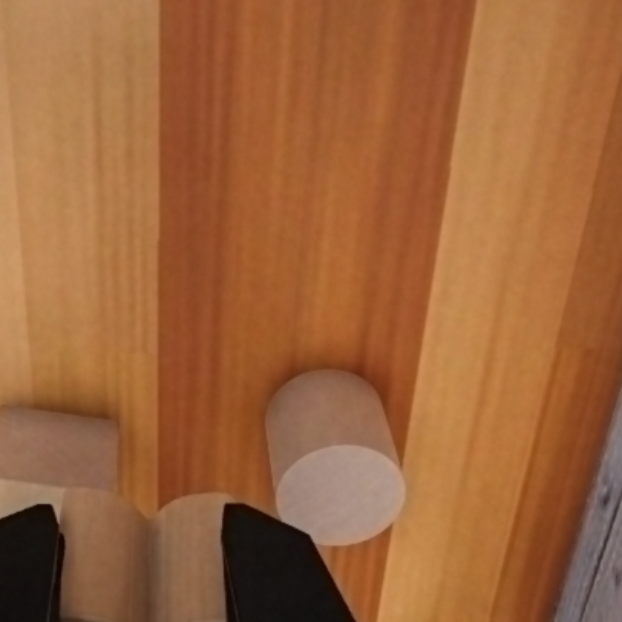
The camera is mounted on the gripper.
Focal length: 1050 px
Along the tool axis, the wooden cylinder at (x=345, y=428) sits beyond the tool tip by 7 centimetres.
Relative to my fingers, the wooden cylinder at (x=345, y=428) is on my right.
